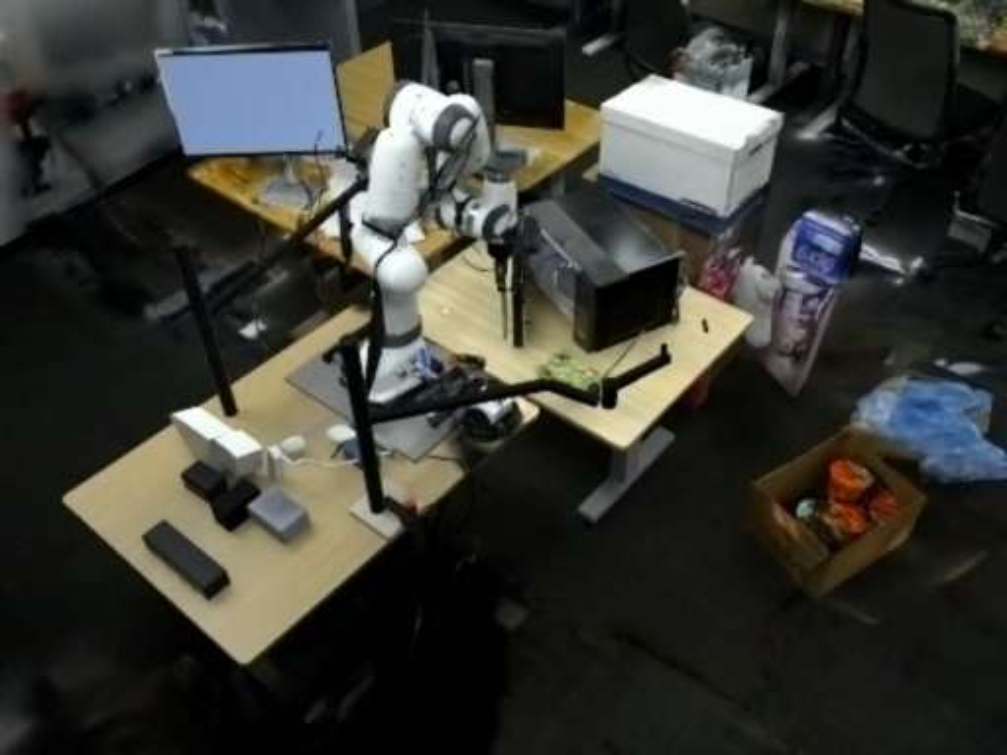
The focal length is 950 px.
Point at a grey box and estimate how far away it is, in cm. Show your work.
Position in the image: (292, 520)
Edge pixels: (256, 497), (302, 532)
Span in pixels = sqrt((302 - 256)^2 + (532 - 497)^2) = 58 px
True span ≈ 13.0 cm
Depth = focal length * true span / span in pixels = 950 * 13.0 / 58 = 212.9 cm
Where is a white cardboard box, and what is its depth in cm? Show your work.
Position in the image: (728, 187)
Edge pixels: (598, 164), (768, 174)
Span in pixels = sqrt((768 - 598)^2 + (174 - 164)^2) = 170 px
True span ≈ 56.8 cm
Depth = focal length * true span / span in pixels = 950 * 56.8 / 170 = 317.4 cm
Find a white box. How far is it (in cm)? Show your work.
Position in the image: (659, 111)
Edge pixels: (616, 95), (764, 140)
Span in pixels = sqrt((764 - 616)^2 + (140 - 95)^2) = 155 px
True span ≈ 51.7 cm
Depth = focal length * true span / span in pixels = 950 * 51.7 / 155 = 316.9 cm
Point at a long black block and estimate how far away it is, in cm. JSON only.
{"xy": [179, 549], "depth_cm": 201.0}
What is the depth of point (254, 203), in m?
3.23
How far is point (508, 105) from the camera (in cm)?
327.4
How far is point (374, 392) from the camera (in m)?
2.31
